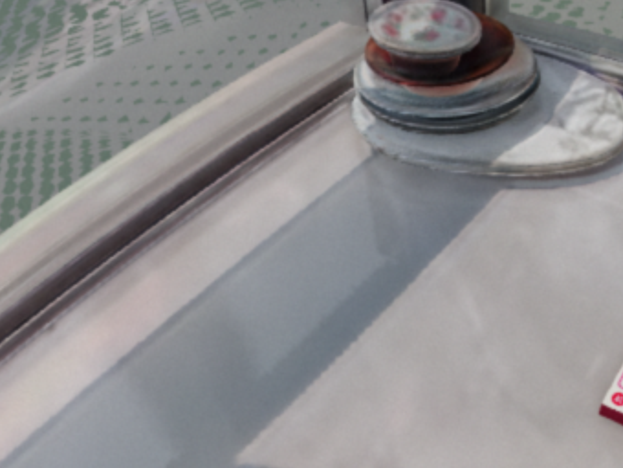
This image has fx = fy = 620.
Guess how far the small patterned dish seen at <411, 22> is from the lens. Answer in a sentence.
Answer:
In camera coordinates, the small patterned dish seen at <411, 22> has a depth of 62.2 cm.
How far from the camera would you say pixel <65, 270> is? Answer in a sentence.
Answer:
Measured from the camera, pixel <65, 270> is 55.0 cm away.
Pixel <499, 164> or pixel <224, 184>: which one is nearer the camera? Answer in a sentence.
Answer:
For pixel <499, 164> versus pixel <224, 184>, closer to the camera is pixel <499, 164>.
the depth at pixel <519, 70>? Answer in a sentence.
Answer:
By my estimate, pixel <519, 70> is 60.3 cm from the camera.
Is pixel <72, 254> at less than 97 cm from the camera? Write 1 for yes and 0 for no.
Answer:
1
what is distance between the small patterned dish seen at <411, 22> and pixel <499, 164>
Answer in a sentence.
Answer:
The vector from the small patterned dish seen at <411, 22> to pixel <499, 164> has a length of 19.4 cm.
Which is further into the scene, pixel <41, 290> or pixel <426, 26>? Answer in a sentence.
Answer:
Out of pixel <41, 290> and pixel <426, 26>, the one further from the camera is pixel <426, 26>.
